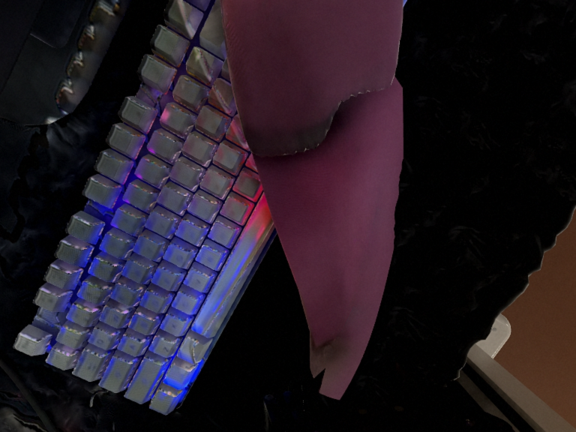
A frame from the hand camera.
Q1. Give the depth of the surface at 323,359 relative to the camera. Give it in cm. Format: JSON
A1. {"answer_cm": 18.7}

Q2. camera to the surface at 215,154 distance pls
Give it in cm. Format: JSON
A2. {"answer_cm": 18.0}

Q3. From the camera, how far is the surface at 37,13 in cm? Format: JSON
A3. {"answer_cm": 12.9}

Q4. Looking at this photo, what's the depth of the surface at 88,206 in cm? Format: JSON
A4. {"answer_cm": 19.1}

